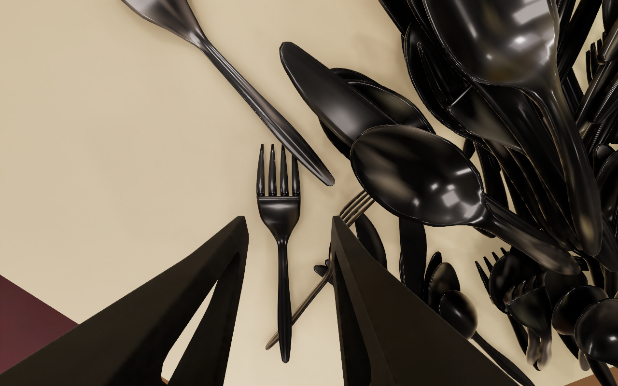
1. which of the black spoon at (518, 47) and the black fork at (285, 208) does the camera see from farther away
the black fork
2. How big is the depth gap between point (517, 222) and point (353, 158)?
1 inch
3. I'd like to know which is nearer the camera: point (495, 145) or the black knife at (308, 81).
the black knife at (308, 81)
4. In this image, which is closer: point (239, 234) or point (464, 39)?
point (464, 39)
